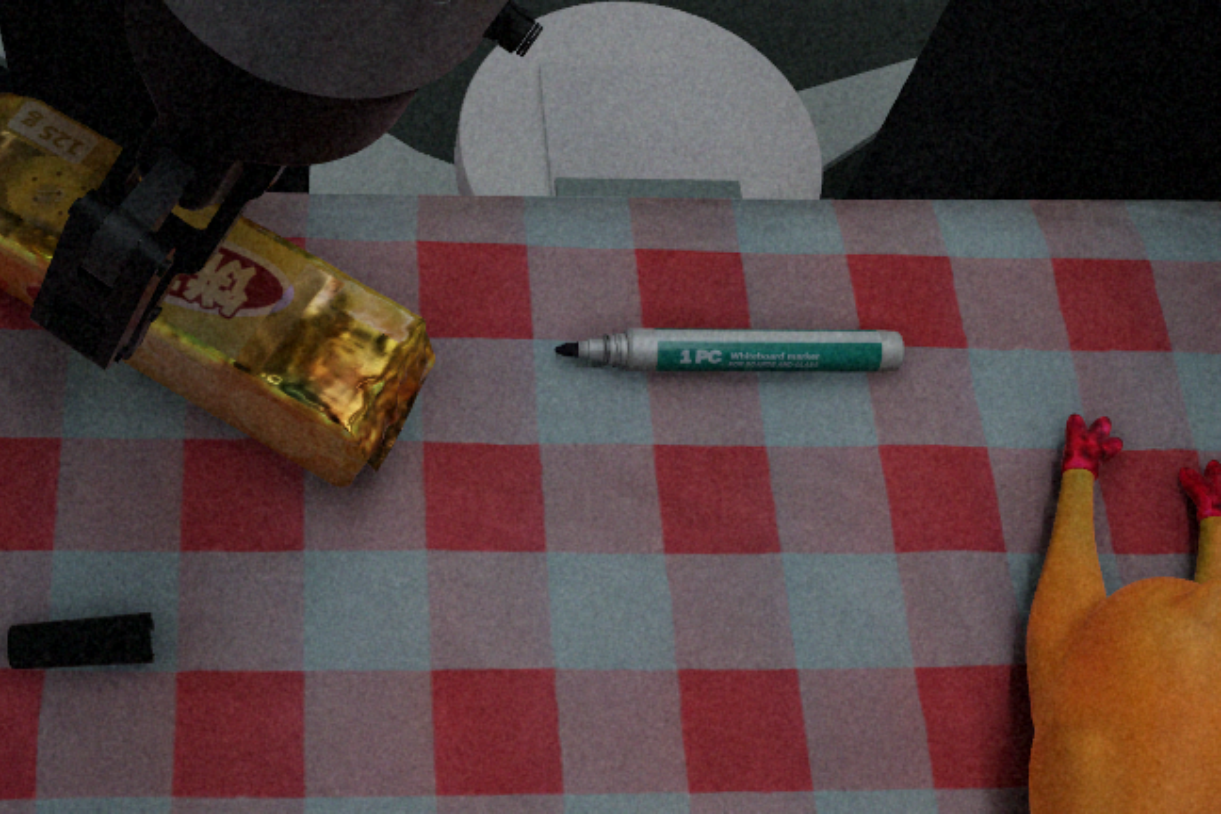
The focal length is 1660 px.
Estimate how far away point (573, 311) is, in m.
0.60
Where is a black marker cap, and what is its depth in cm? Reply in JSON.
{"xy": [57, 647], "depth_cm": 51.4}
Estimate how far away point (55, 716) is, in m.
0.51
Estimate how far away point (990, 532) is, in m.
0.58
